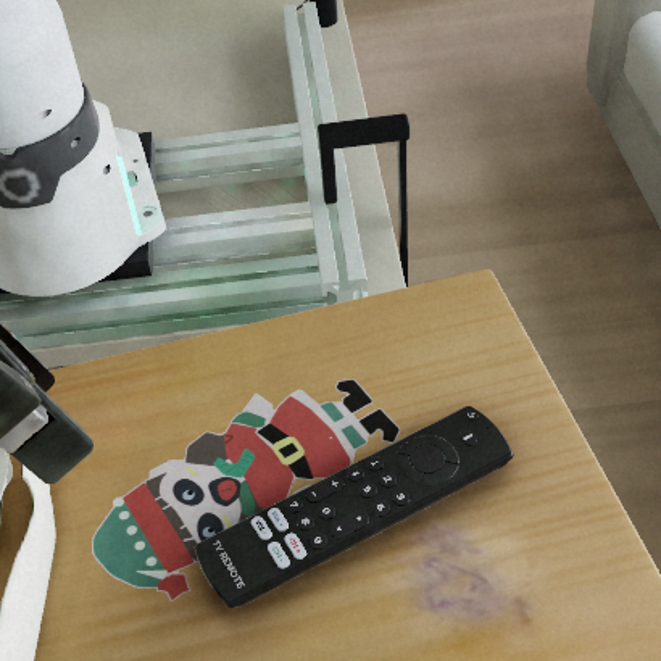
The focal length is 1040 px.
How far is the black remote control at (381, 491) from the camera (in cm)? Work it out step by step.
Physical size ≈ 15.8 cm
Edge pixels: (208, 580), (499, 431)
Size in the image = √((499 - 208)² + (580 - 431)²) = 327 px
Distance = focal length × physical size / size in the image = 1040 × 15.8 / 327 = 50.3 cm
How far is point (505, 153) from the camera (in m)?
2.200
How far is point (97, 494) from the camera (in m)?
0.527
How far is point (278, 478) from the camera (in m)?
0.520
